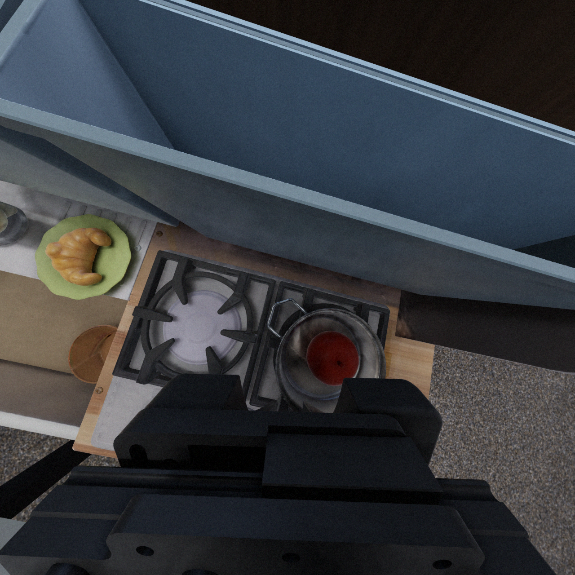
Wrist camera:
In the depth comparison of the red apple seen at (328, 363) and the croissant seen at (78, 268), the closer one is the red apple.
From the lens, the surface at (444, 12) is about 116 mm away.
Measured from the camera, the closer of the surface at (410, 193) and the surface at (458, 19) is the surface at (410, 193).
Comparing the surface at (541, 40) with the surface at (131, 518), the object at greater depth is the surface at (541, 40).
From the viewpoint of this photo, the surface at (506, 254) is 49 mm away.
